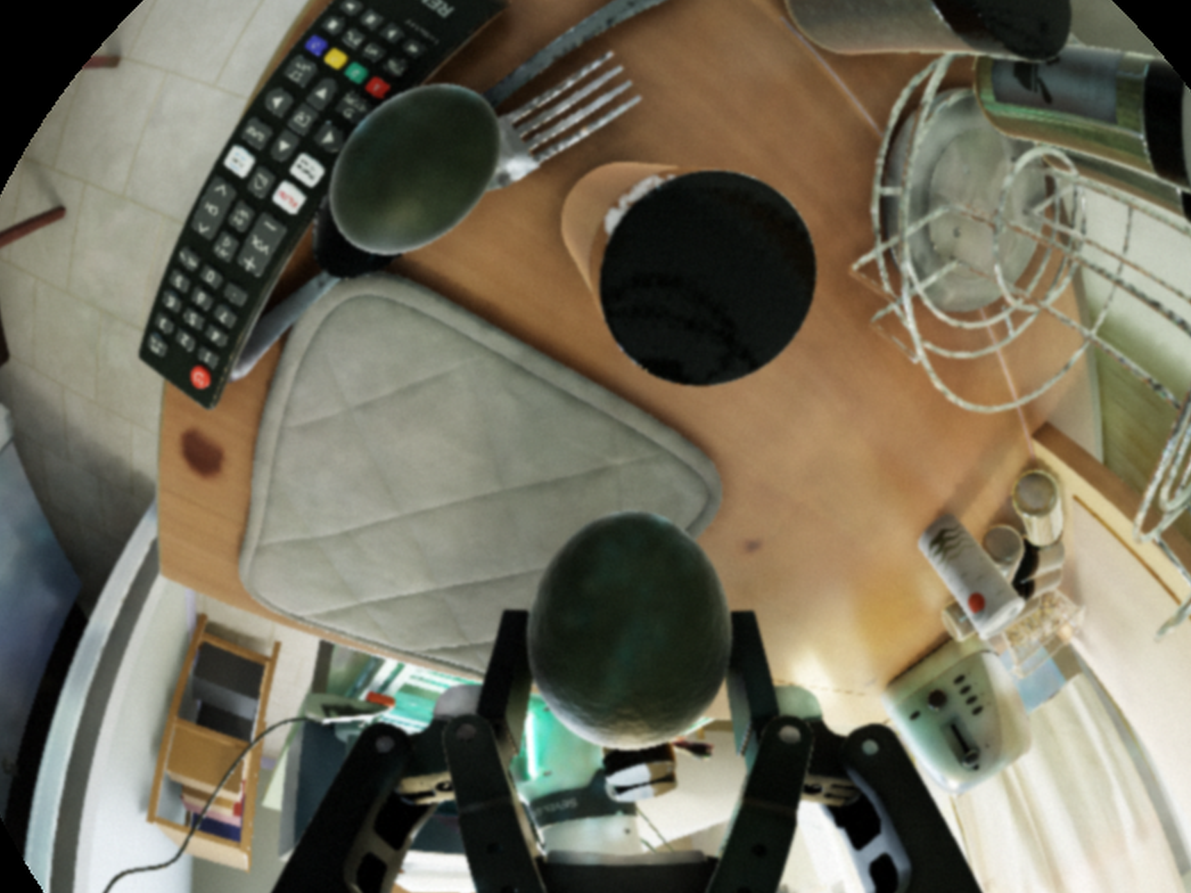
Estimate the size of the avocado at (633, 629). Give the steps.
True size ≈ 5.2 cm
Endpoints: (527, 629), (730, 629)
Size in pixels = 730 − 527 = 203 px
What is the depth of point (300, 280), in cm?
13.3
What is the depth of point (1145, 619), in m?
0.245
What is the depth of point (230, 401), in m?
0.152
